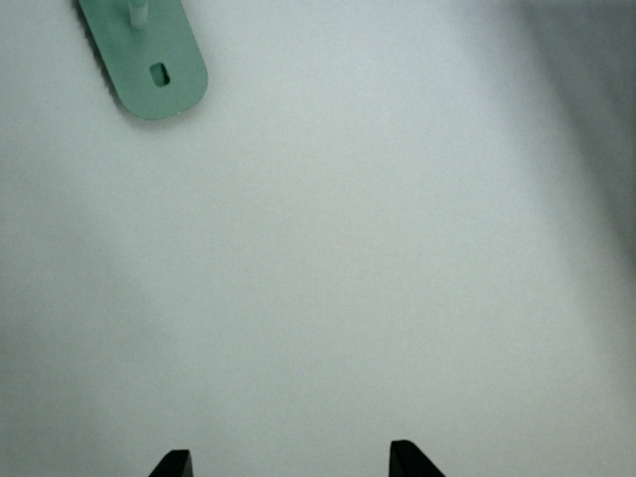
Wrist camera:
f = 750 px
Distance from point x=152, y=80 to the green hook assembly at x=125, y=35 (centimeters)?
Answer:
1.2cm
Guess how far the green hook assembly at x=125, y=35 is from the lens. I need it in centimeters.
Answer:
18.3cm
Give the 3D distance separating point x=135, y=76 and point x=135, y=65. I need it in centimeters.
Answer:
0.3cm
